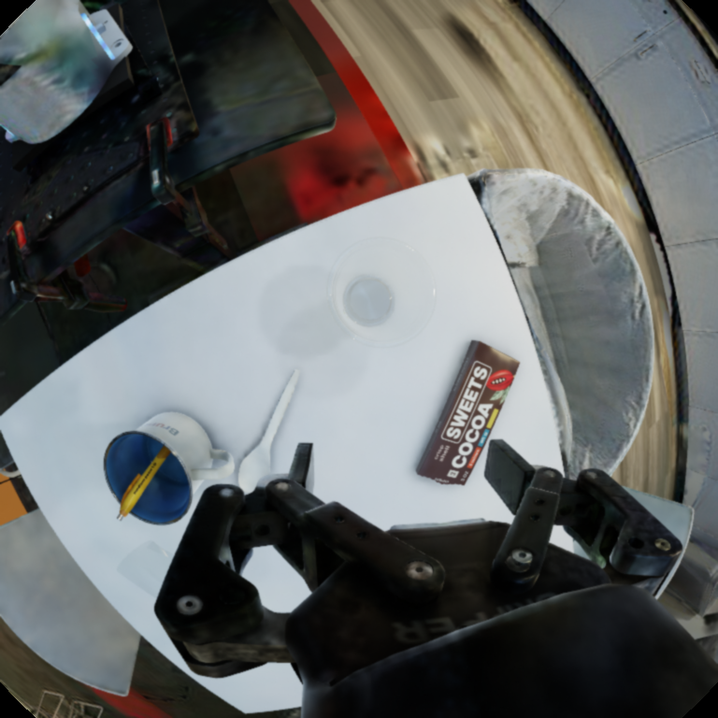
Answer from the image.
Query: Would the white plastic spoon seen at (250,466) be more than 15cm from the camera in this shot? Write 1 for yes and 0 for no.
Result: 1
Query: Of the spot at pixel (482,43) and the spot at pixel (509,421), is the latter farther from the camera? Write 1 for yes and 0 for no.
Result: 0
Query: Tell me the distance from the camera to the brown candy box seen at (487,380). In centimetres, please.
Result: Somewhere near 35.2cm.
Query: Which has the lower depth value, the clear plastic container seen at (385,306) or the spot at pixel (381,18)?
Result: The clear plastic container seen at (385,306), I think.
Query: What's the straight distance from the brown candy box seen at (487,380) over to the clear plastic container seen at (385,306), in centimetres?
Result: Roughly 14.1cm.
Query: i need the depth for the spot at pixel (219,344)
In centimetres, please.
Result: The depth is 33.1cm.
